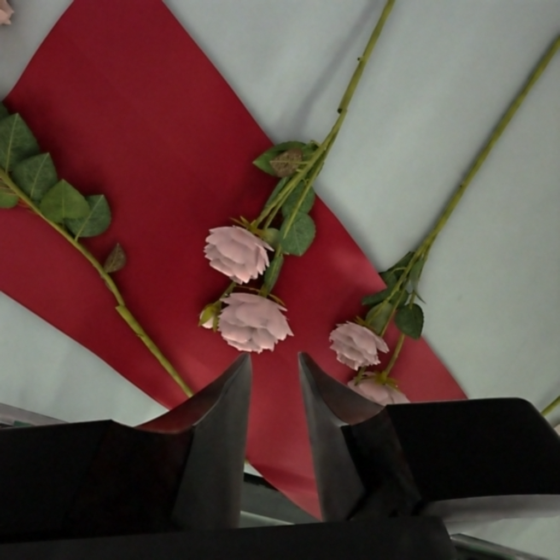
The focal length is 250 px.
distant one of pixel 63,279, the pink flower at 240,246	pixel 63,279
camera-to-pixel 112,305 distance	23.6 cm
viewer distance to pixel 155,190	21.2 cm
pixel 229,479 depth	8.6 cm
